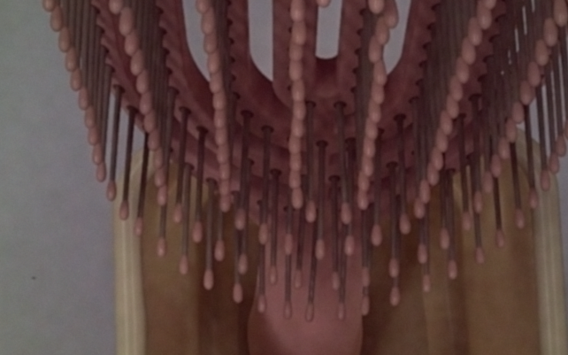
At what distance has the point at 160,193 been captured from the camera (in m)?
0.162

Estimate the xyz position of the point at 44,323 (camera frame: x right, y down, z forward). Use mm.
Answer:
(-66, 40, 303)

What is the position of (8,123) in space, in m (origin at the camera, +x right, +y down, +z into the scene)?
(-0.077, -0.015, 0.307)

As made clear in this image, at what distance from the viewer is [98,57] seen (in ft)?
0.521

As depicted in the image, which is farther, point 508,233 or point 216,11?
point 508,233

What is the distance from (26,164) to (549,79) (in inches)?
7.15

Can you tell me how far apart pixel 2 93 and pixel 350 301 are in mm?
132

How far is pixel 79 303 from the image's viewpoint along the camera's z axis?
30.3cm

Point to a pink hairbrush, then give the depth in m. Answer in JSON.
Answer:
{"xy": [250, 145], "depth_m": 0.179}

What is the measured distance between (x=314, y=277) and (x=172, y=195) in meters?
0.061

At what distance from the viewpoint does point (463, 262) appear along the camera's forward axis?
11.44 inches

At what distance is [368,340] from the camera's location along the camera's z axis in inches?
11.63

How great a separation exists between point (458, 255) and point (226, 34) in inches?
6.30

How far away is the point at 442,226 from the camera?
0.170 m

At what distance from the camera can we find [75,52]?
13.7cm

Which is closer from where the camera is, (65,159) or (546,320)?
(546,320)

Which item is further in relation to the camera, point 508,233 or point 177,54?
point 508,233

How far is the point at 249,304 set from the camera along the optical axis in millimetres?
297
